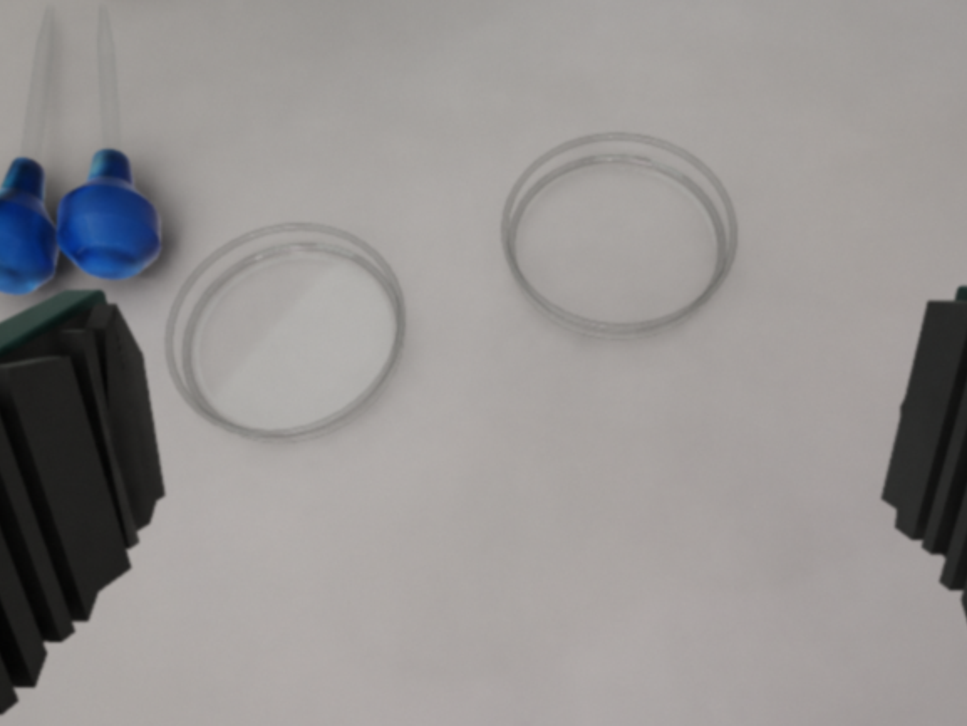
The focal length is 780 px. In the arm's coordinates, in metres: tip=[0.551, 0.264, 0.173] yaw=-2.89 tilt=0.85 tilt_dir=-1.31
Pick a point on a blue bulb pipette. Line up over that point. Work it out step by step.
Blue bulb pipette: pixel (106, 232)
Where the gripper would land: (534, 624)
Error right in the image ~ -0.152 m
Error up in the image ~ 0.132 m
Image right, in the arm's axes = (cos(yaw), sin(yaw)) = (cos(-2.89), sin(-2.89)) = (-0.969, -0.249)
Image up, in the arm's axes = (-sin(yaw), cos(yaw)) = (0.249, -0.969)
Move = error right * image right + error up * image up = -0.152 * (-0.969, -0.249) + 0.132 * (0.249, -0.969) = (0.180, -0.090) m
Goal = tip + move = (0.551, 0.264) + (0.180, -0.090) = (0.731, 0.174) m
Distance to move = sqrt(0.180**2 + (-0.090)**2) = 0.201 m
Lined up before moving (within 0.02 m)? 0.201 >= 0.02, so no
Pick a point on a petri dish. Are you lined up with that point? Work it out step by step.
Petri dish: pixel (630, 223)
Where the gripper would land: (534, 624)
Error right in the image ~ 0.038 m
Error up in the image ~ 0.151 m
Image right, in the arm's axes = (cos(yaw), sin(yaw)) = (cos(-2.89), sin(-2.89)) = (-0.969, -0.249)
Image up, in the arm's axes = (-sin(yaw), cos(yaw)) = (0.249, -0.969)
Move = error right * image right + error up * image up = 0.038 * (-0.969, -0.249) + 0.151 * (0.249, -0.969) = (0.001, -0.156) m
Goal = tip + move = (0.551, 0.264) + (0.001, -0.156) = (0.552, 0.108) m
Distance to move = sqrt(0.001**2 + (-0.156)**2) = 0.156 m
Lined up (within 0.02 m)? 0.156 >= 0.02, so no
